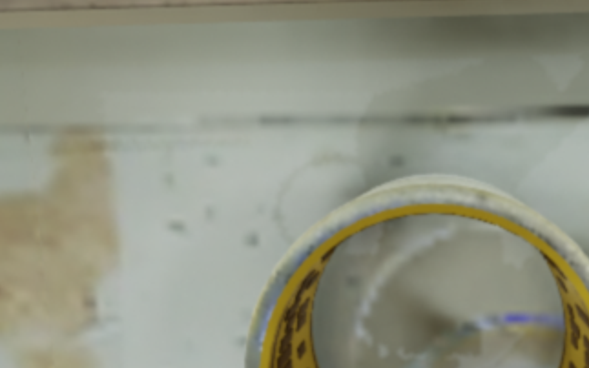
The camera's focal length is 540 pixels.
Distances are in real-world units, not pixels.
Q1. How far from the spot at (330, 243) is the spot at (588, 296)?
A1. Close to 0.056 m.

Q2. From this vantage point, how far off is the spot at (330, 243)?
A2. Maybe 0.116 m.

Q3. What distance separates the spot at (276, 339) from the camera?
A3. It's roughly 0.124 m from the lens.

